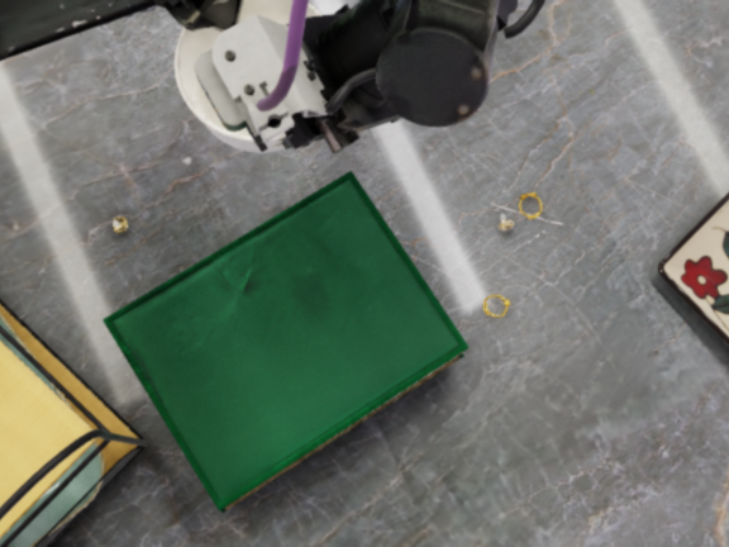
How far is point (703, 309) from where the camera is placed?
33.73 inches

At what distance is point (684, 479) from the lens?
848 mm

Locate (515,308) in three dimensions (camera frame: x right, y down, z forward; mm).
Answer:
(135, 31, 868)

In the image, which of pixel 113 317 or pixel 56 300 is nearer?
pixel 113 317

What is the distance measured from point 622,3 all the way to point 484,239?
0.276 metres

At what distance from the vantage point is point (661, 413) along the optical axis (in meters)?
0.859

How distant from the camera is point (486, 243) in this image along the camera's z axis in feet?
2.880

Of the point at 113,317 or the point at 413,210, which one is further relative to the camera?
the point at 413,210

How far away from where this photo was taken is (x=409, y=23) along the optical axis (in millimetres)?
470

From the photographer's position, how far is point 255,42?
519 millimetres

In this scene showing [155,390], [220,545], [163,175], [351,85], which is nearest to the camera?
[351,85]

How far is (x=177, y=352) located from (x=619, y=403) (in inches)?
15.26

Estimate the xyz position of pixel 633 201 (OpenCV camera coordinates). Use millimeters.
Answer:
(248, -66, 897)

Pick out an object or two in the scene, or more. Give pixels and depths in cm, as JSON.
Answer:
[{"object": "green jewelry box", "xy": [271, 328], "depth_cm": 75.8}]

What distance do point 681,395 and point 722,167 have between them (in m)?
0.219

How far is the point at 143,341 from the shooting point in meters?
0.748

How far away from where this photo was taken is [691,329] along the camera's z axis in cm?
87.7

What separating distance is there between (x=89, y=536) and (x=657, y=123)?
62.6 cm
